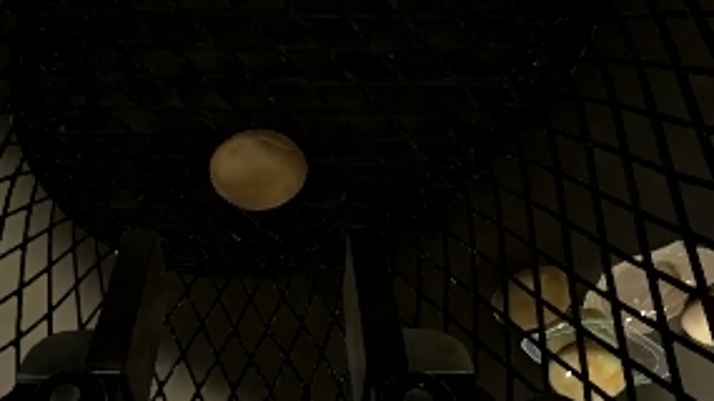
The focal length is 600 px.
**Question:** Hey, is the hand aimed at the spot at pixel 439,209 to within about 2 cm? Reply YES or NO.
**Answer:** NO

**Question:** Lateral offset direction of the spot at pixel 66,3 relative to the TCP: left or right?
**Answer:** left

**Question:** Tell the distance of the fingers tips to the spot at pixel 281,387. A rough figure will do.
**Answer:** 13 cm

**Question:** how much further forward from the fingertips to the spot at pixel 439,209
A rough figure will do.
**Answer:** 3 cm

**Question:** Ignoring left-right and up-down, how far ahead of the fingers along the gripper's axis is the spot at pixel 66,3? A rough figure will do.
**Answer:** 2 cm

